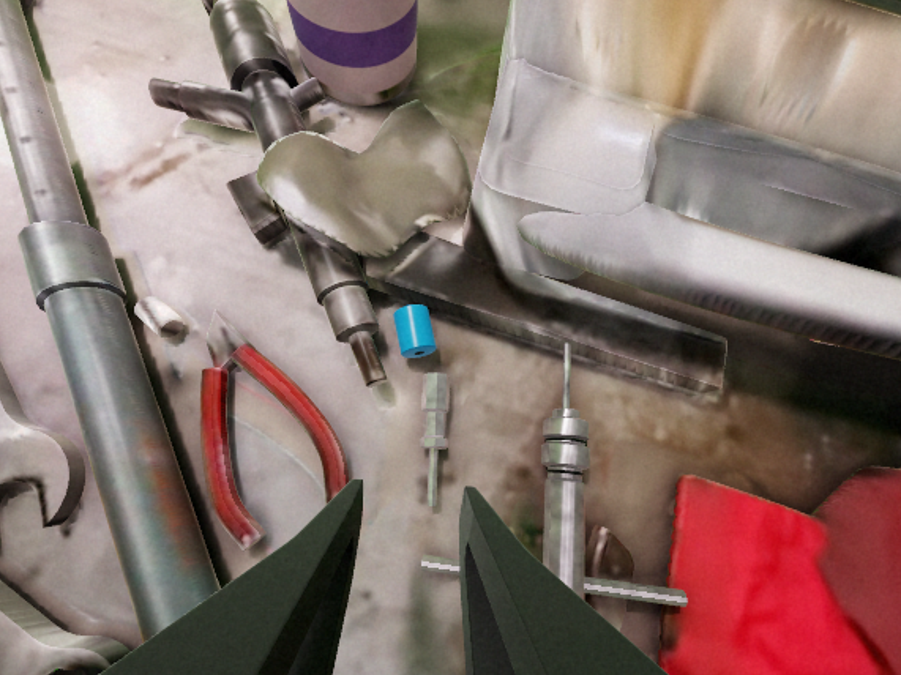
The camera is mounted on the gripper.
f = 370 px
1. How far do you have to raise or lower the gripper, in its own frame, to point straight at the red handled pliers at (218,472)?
24 mm down
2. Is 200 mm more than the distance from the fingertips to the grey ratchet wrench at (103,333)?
yes
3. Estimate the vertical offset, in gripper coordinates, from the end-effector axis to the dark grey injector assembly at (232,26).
150 mm up
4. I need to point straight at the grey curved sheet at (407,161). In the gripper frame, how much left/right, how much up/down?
5 mm left / 93 mm up
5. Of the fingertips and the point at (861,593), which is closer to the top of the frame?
the fingertips
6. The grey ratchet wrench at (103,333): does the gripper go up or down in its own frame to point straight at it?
up
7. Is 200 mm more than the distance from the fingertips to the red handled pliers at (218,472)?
yes
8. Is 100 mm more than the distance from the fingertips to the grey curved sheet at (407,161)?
no
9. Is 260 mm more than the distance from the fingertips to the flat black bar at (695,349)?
yes
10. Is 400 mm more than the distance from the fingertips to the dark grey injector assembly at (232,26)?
yes
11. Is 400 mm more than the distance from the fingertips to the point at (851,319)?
yes
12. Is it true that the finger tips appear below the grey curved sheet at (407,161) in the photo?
yes
